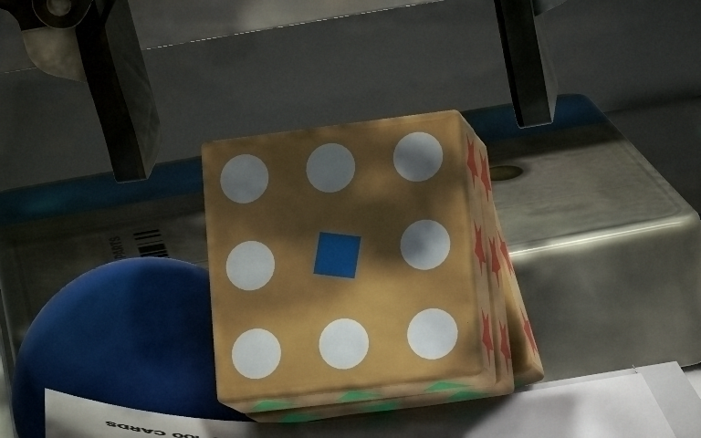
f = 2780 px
Question: Which of point (156, 232) and point (126, 98) is at the front, depth-wise? Reply in plain English.
Answer: Closer: point (126, 98)

Question: Depth estimate for the puzzle cube at pixel (412, 300), please. I need it in cm. Reply in plain English.
Answer: It's 57.0 cm away.

Question: need distance point (487, 340) to the puzzle cube at pixel (412, 300)
I need it in cm. Reply in plain English.
Answer: ~1.9 cm

Question: Is point (240, 394) or is point (688, 179) the farther one from the camera? Reply in plain English.
Answer: Point (688, 179) is deeper.

